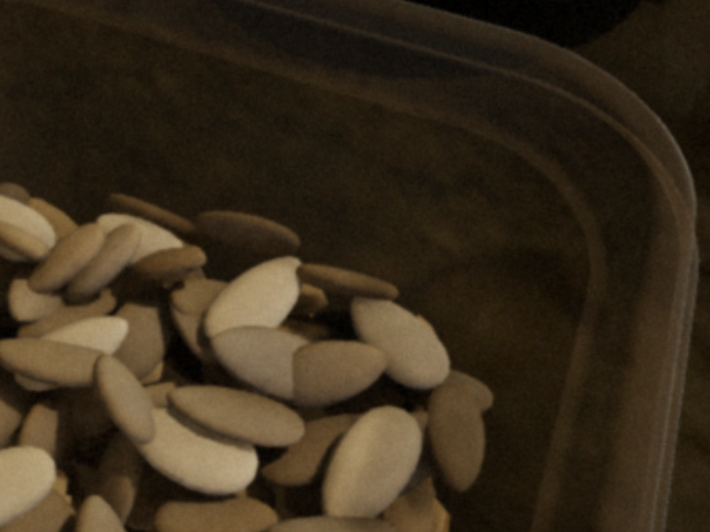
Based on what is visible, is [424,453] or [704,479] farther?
[704,479]

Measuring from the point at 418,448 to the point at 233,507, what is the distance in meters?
0.03

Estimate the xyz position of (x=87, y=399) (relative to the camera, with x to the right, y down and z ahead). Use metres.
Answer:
(-0.041, 0.021, 0.127)

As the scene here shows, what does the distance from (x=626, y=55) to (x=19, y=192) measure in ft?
0.55

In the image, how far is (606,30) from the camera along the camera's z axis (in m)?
0.24

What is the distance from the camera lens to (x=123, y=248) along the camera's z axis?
0.13 metres

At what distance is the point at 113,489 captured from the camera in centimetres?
11.7

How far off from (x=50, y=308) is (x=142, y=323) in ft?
0.05

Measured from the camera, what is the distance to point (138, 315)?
0.443ft

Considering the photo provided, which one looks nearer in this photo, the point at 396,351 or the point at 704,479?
the point at 396,351

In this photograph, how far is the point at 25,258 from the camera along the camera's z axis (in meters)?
0.14

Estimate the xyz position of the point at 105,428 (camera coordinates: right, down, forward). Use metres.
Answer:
(-0.039, 0.025, 0.128)

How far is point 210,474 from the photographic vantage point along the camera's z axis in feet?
0.37

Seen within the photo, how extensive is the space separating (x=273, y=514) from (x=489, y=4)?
7.17 inches

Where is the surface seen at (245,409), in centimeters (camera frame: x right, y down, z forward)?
(-1.6, 2.1, 11.8)

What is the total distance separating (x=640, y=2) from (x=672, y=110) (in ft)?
0.16

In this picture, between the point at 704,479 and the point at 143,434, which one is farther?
the point at 704,479

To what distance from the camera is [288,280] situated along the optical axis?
13.6 cm

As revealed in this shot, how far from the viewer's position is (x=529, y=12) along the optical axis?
24.6 cm

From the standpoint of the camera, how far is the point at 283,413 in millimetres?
120
